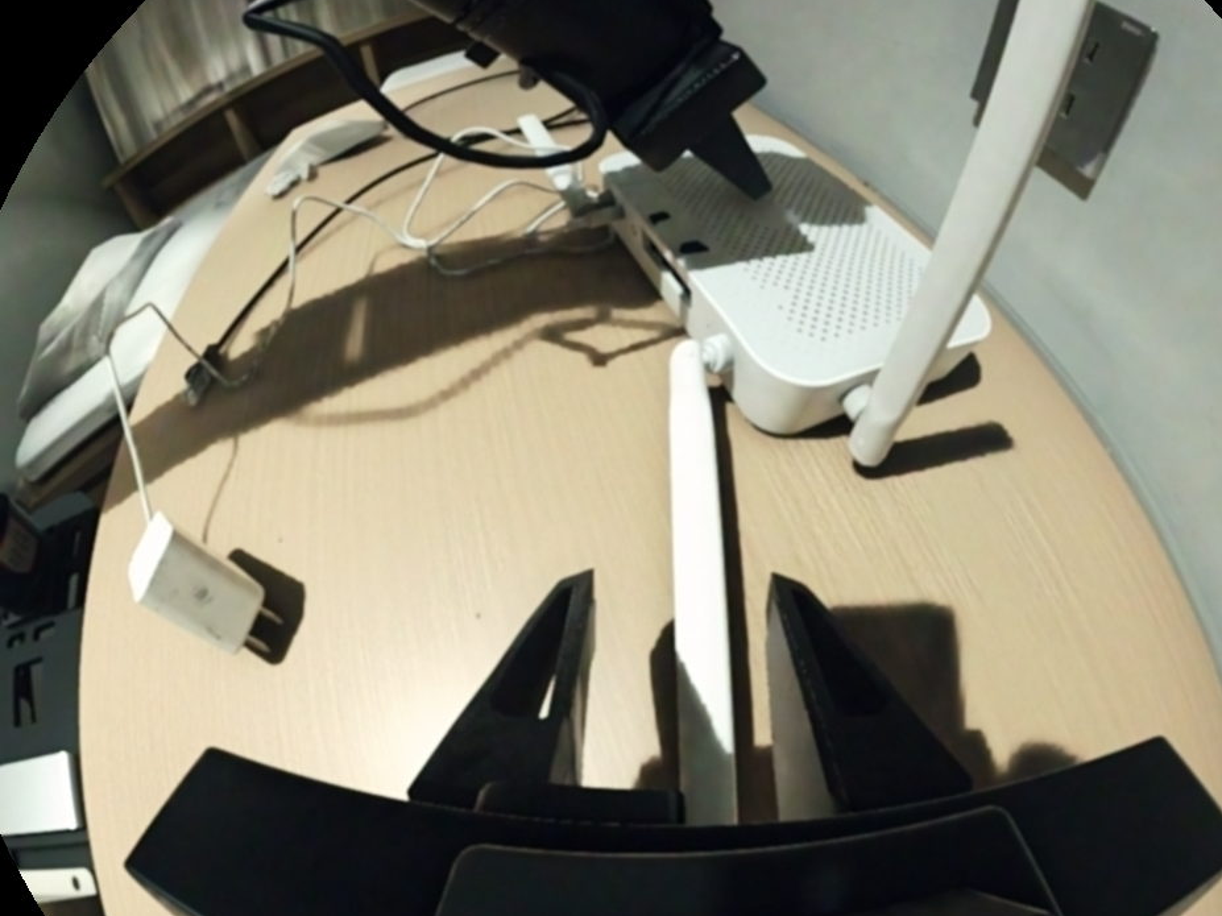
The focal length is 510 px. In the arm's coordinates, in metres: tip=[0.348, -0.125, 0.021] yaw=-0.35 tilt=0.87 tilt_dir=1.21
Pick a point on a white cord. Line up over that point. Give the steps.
White cord: at (198, 357)
Going straight down, the gripper lands at: (680, 620)
Offset right in the picture ≈ -0.269 m
Offset up in the picture ≈ 0.130 m
Picture right, in the arm's axes = (cos(yaw), sin(yaw)) = (cos(-0.35), sin(-0.35)) = (0.939, -0.343)
Picture up, in the arm's axes = (-sin(yaw), cos(yaw)) = (0.343, 0.939)
Move = offset right × picture right + offset up × picture up = -0.269 × (0.939, -0.343) + 0.130 × (0.343, 0.939) = (-0.208, 0.214) m
Target = tip + move = (0.348, -0.125) + (-0.208, 0.214) = (0.140, 0.089) m
Length of the move = √((-0.208)² + 0.214²) = 0.298 m
Lined up to begin with (within 0.02 m)? 0.298 ≥ 0.02, so no
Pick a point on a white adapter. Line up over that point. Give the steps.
White adapter: at (228, 595)
Going straight down, the gripper lands at: (680, 620)
Offset right in the picture ≈ -0.150 m
Offset up in the picture ≈ -0.004 m
Picture right, in the arm's axes = (cos(yaw), sin(yaw)) = (cos(-0.35), sin(-0.35)) = (0.939, -0.343)
Picture up, in the arm's axes = (-sin(yaw), cos(yaw)) = (0.343, 0.939)
Move = offset right × picture right + offset up × picture up = -0.150 × (0.939, -0.343) + (-0.004) × (0.343, 0.939) = (-0.142, 0.048) m
Target = tip + move = (0.348, -0.125) + (-0.142, 0.048) = (0.206, -0.077) m
Length of the move = √((-0.142)² + 0.048²) = 0.150 m
Lined up to begin with (within 0.02 m)? 0.150 ≥ 0.02, so no
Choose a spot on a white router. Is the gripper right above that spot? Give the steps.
White router: at (895, 314)
Going straight down, the gripper lands at: (680, 620)
Offset right in the picture ≈ 0.084 m
Offset up in the picture ≈ 0.114 m
Picture right, in the arm's axes = (cos(yaw), sin(yaw)) = (cos(-0.35), sin(-0.35)) = (0.939, -0.343)
Picture up, in the arm's axes = (-sin(yaw), cos(yaw)) = (0.343, 0.939)
Move = offset right × picture right + offset up × picture up = 0.084 × (0.939, -0.343) + 0.114 × (0.343, 0.939) = (0.118, 0.078) m
Target = tip + move = (0.348, -0.125) + (0.118, 0.078) = (0.466, -0.047) m
Length of the move = √(0.118² + 0.078²) = 0.141 m
Lined up (within 0.02 m)? 0.141 ≥ 0.02, so no
